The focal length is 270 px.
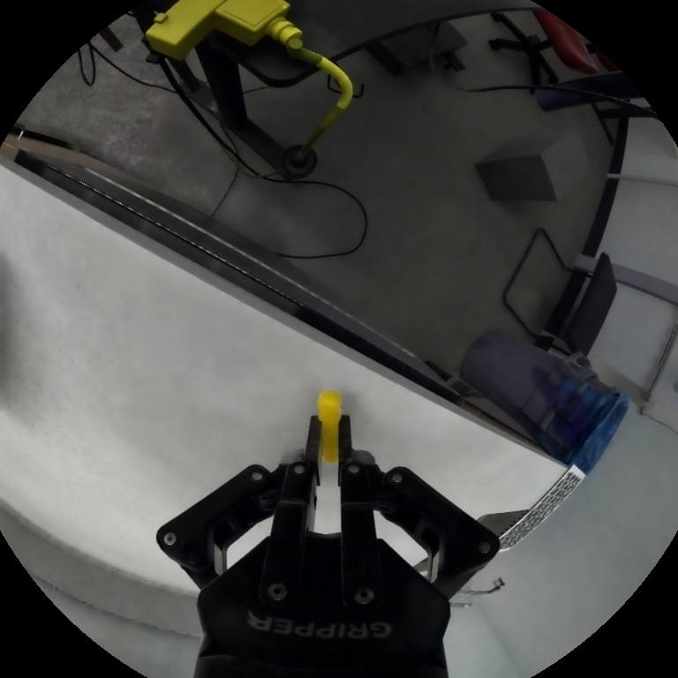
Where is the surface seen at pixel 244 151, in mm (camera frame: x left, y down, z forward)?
(341, -674, 758)

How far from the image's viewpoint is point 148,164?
67.2 cm

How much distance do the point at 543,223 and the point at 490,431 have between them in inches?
62.18

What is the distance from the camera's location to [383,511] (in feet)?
0.342

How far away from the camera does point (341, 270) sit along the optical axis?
40.26 inches

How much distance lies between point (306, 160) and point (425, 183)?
83.1 cm

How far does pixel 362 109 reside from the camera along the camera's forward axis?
0.774 meters

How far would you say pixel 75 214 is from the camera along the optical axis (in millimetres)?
93

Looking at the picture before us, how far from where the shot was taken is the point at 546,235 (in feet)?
3.836

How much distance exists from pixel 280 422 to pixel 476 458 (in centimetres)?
23.9

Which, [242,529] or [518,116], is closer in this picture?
[242,529]

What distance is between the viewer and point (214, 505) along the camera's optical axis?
0.084m

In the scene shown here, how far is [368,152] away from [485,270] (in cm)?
79.1

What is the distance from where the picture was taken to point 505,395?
101.5 cm

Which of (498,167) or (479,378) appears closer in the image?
(498,167)

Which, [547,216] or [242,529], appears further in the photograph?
[547,216]

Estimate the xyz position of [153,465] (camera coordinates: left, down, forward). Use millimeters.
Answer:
(157, 107, 171)
